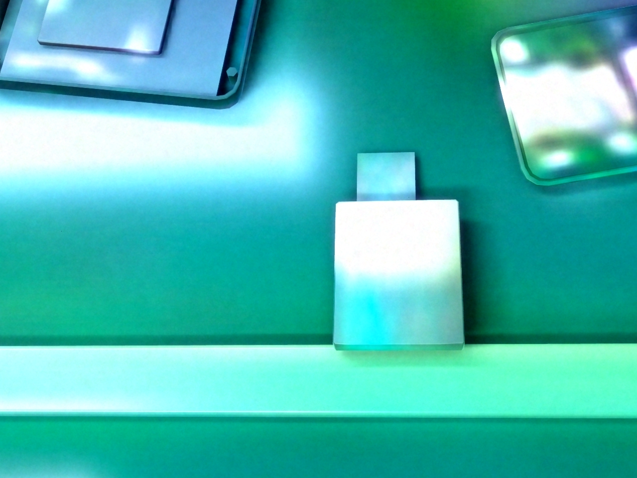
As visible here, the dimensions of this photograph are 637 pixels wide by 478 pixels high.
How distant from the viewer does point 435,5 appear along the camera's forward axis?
1.905 feet

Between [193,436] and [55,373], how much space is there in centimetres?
8.5

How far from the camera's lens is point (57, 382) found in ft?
1.656

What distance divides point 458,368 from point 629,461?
0.321 ft

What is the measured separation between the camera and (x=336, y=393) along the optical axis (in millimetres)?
488

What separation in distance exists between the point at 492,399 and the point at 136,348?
19.6cm

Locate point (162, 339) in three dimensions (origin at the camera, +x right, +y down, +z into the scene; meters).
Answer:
(-0.089, 0.057, 0.520)

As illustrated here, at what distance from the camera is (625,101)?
0.540 m

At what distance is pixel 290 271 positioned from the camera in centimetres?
52.7

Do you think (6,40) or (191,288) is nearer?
(191,288)

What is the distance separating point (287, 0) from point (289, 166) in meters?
0.119

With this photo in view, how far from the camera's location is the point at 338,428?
1.600 ft

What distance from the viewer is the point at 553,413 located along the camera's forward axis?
47.4 cm

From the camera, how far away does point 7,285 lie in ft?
1.775

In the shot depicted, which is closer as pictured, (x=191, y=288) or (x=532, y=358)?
(x=532, y=358)

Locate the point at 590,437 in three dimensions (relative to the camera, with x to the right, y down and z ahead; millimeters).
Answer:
(141, 103, 474)

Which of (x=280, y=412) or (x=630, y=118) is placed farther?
(x=630, y=118)
